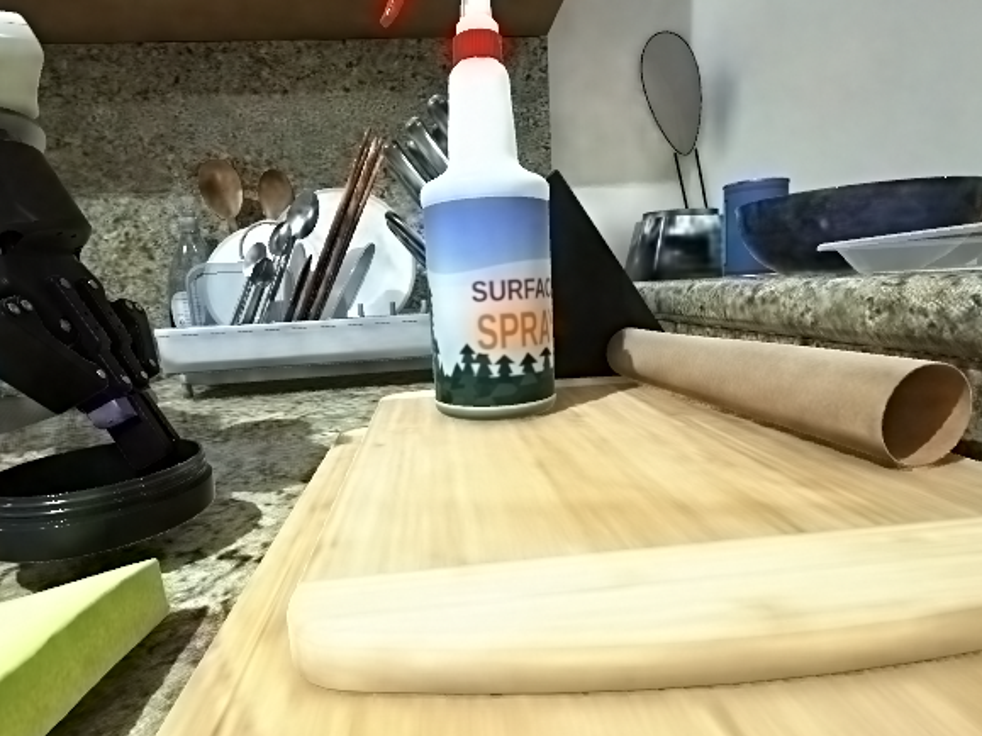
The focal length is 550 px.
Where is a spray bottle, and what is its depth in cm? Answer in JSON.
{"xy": [470, 299], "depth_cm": 34.0}
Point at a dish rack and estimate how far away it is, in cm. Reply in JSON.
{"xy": [353, 348], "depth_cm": 67.0}
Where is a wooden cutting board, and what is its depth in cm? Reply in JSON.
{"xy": [585, 497], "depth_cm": 22.1}
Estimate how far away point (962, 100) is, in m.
1.15
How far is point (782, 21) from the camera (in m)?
1.09
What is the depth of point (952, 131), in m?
1.16
